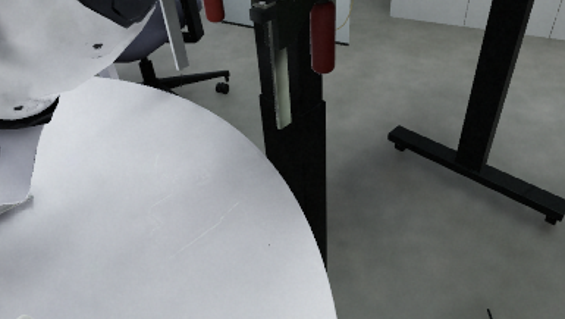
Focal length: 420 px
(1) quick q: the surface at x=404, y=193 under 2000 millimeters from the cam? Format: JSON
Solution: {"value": true}
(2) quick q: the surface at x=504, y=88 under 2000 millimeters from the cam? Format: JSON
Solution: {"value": true}
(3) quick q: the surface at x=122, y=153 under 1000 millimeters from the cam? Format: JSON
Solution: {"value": true}
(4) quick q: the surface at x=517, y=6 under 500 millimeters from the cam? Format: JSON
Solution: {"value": false}
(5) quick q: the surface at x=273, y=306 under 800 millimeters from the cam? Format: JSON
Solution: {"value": true}
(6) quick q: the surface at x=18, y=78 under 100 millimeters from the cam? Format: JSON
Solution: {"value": false}
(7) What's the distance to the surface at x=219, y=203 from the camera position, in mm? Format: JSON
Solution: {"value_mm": 422}
